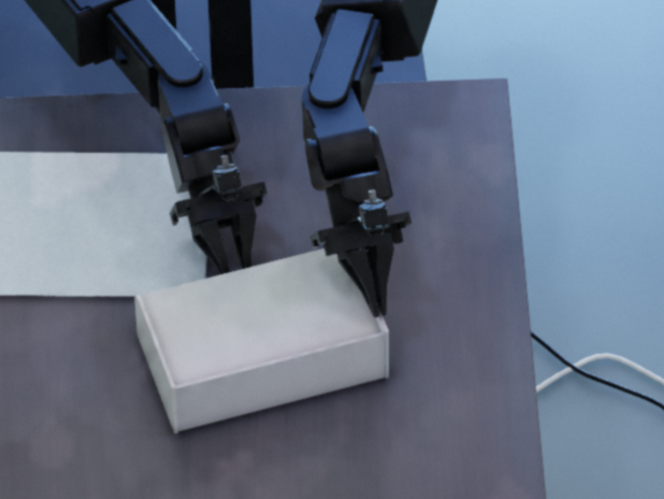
Report the depth value at the white drawer box located at 204,368. Measure in centimeters.
~448cm.
Report the depth value at point 0,423. Measure in centimeters.
~452cm.
Say the depth of point 438,350. Measure in centimeters.
~458cm.
Which sits closer to the camera, point 276,70 or point 187,318, in this frame?
Point 187,318.
How far apart, point to point, are point 19,116 and the white drawer box located at 204,368? Measure in centimeters.
~48cm.
Range to point 657,60? Measure in centimeters.
~586cm.
